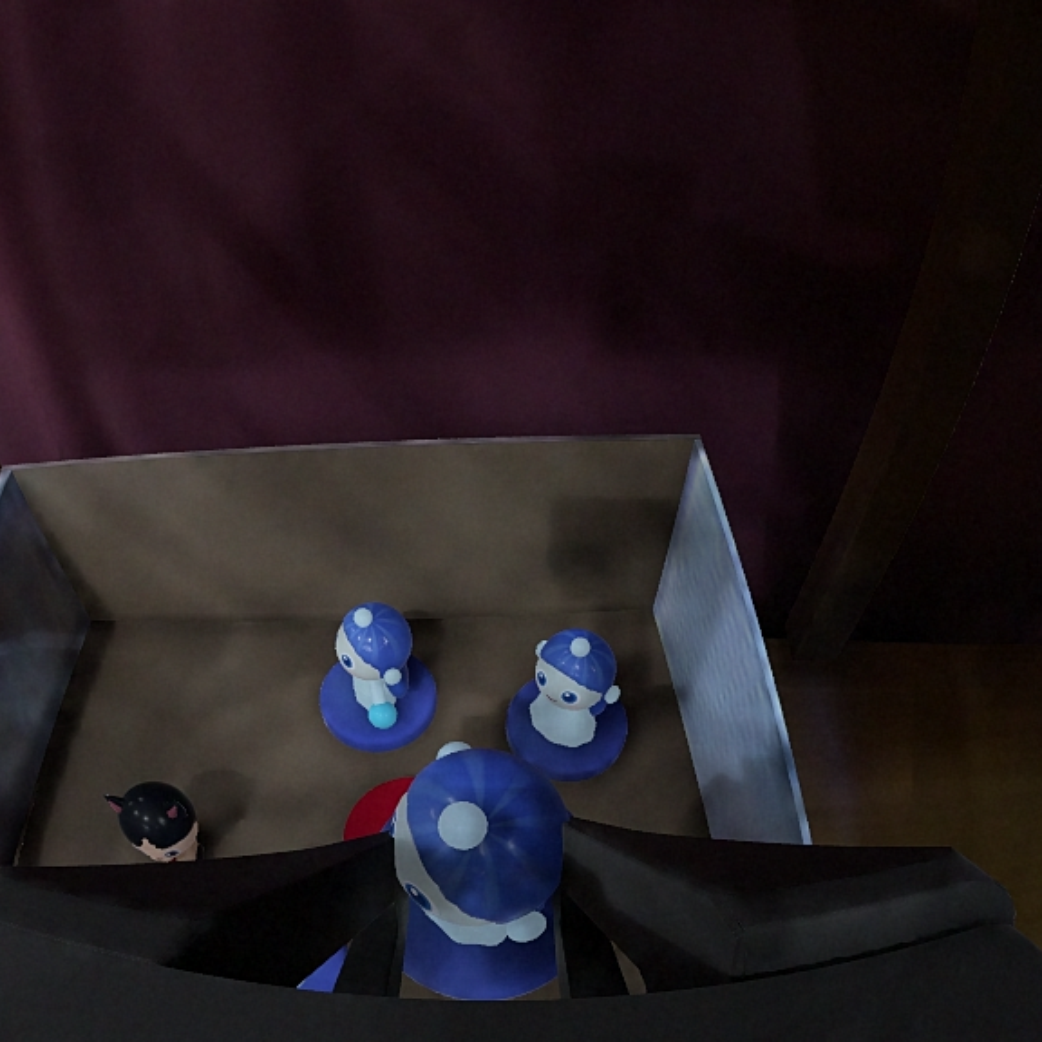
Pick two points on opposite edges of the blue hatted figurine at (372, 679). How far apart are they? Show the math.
Real size ≈ 4.2 cm
Edges: (320, 704), (418, 658)
Size in the image = √((418 - 320)² + (704 - 658)²) = 108 px
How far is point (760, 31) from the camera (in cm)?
15.9
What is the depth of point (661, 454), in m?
0.237
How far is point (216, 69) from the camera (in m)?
0.195
